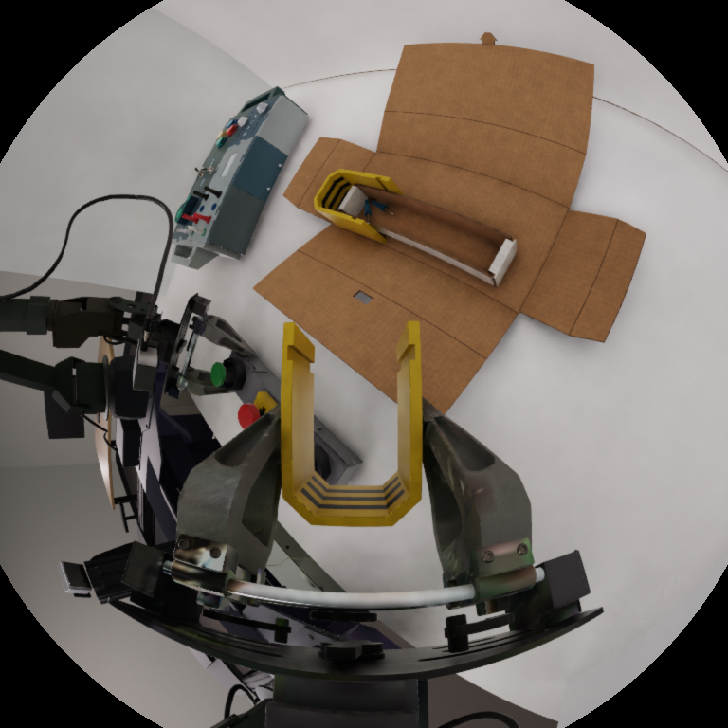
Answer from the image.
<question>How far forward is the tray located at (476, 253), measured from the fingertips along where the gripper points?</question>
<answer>6.2 in</answer>
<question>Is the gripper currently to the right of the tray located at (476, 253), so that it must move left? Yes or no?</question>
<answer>no</answer>
